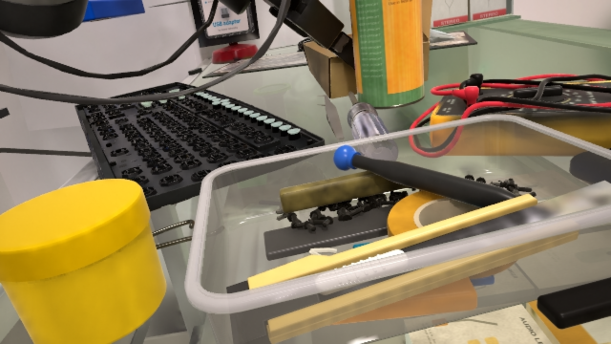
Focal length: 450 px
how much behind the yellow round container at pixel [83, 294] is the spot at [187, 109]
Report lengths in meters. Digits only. 0.343
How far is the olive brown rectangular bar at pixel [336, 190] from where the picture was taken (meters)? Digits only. 0.221
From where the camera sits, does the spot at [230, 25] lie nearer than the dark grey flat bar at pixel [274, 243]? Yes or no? No
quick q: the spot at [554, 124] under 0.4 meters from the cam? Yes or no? Yes
